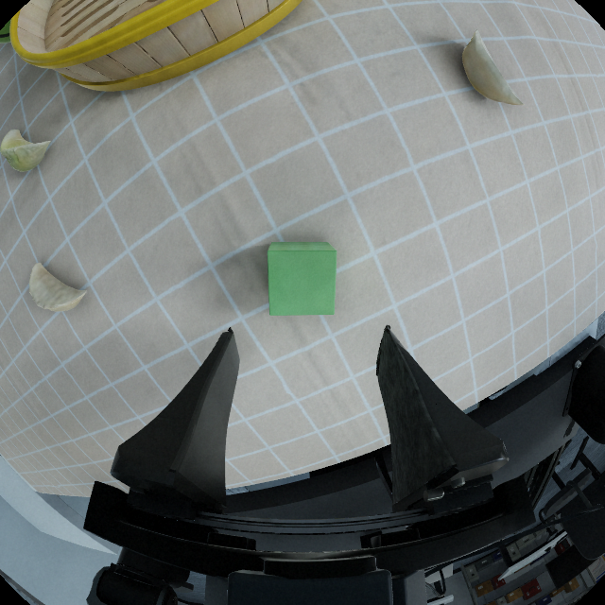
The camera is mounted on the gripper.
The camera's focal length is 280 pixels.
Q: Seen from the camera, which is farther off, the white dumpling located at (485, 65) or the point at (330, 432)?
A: the point at (330, 432)
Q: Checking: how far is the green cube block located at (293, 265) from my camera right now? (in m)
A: 0.137 m
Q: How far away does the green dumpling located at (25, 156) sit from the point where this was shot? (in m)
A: 0.113 m
